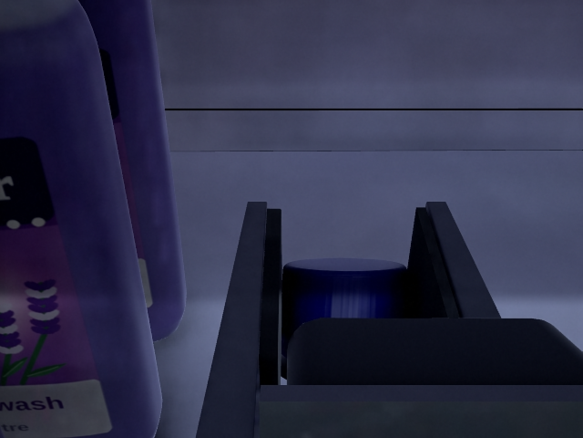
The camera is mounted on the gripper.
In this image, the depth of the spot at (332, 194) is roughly 47.4 centimetres.
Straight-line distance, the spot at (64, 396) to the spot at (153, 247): 8.5 centimetres.
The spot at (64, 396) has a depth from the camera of 24.5 centimetres.
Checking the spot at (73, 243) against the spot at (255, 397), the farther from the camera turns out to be the spot at (73, 243).
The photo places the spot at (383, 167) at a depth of 50.7 centimetres.
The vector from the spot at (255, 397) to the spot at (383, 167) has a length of 43.2 centimetres.
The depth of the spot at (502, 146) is 53.0 centimetres.
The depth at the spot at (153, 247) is 30.4 centimetres.
